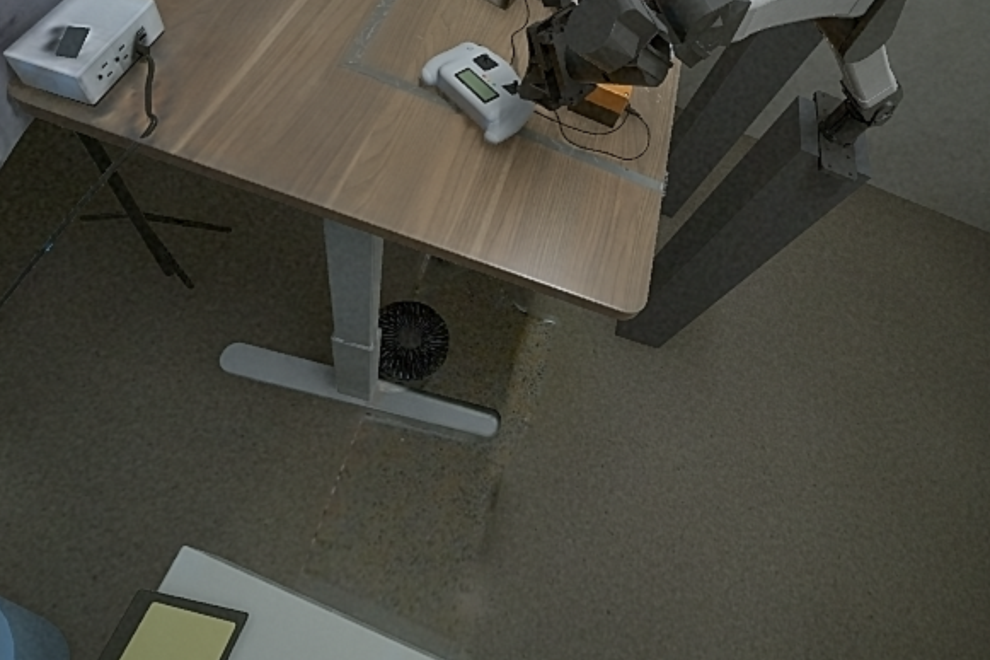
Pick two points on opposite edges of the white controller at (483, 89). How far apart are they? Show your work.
True size ≈ 14.8 cm
Edges: (443, 52), (522, 125)
Size in the image = sqrt((522 - 443)^2 + (125 - 52)^2) = 108 px
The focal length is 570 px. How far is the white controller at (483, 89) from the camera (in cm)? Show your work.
Distance = focal length * true size / size in the image = 570 * 14.8 / 108 = 78.1 cm
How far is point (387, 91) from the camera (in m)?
0.75
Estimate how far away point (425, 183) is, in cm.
69.8
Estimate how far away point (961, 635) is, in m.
1.54
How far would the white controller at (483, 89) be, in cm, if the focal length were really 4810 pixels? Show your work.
Distance = focal length * true size / size in the image = 4810 * 14.8 / 108 = 659.1 cm
